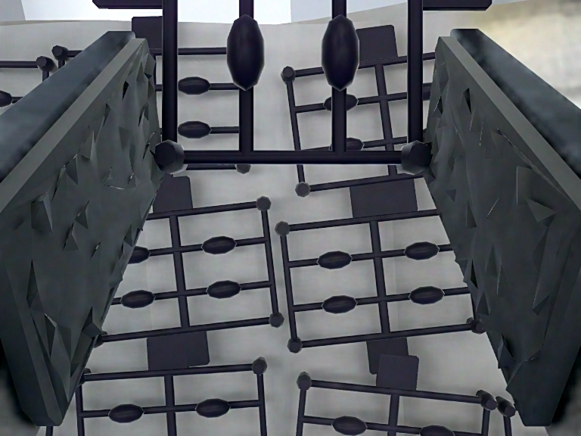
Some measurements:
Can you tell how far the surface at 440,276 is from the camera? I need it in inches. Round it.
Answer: 8in
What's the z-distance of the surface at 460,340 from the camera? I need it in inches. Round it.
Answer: 8in
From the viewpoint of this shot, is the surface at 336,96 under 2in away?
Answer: No
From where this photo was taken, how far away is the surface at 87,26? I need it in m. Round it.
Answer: 0.21m
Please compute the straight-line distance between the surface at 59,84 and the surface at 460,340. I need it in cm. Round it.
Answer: 17cm
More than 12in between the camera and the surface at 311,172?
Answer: No
